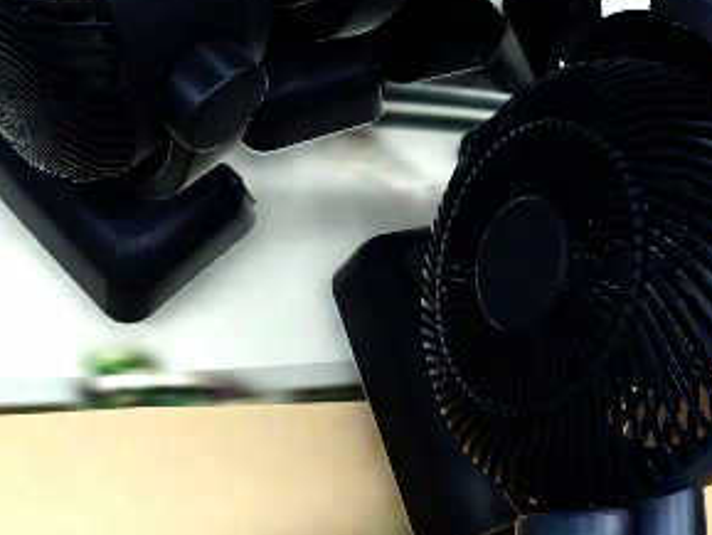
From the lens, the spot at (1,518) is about 284 millimetres away.
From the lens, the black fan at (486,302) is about 231 millimetres away.
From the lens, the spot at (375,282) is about 353 millimetres away.
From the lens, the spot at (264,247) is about 407 millimetres away.
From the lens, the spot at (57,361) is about 334 millimetres away.
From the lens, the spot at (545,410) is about 196 millimetres away.
